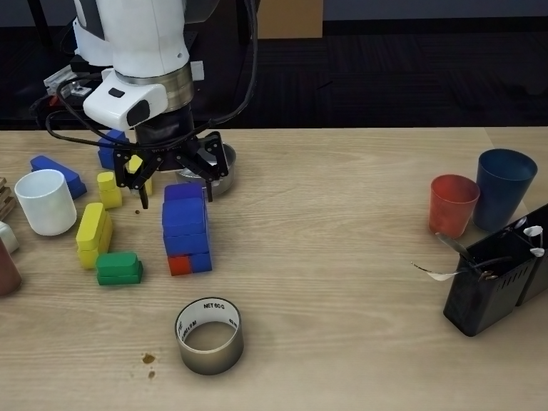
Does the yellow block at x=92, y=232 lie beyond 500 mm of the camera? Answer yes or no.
Yes
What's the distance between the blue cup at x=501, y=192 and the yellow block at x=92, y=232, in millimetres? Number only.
627
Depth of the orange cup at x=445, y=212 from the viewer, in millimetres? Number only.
791
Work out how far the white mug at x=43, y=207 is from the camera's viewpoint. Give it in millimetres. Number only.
816
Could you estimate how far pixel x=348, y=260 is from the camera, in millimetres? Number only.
801
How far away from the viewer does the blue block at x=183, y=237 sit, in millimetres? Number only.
740
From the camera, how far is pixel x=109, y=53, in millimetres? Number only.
1193
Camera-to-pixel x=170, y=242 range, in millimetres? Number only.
744
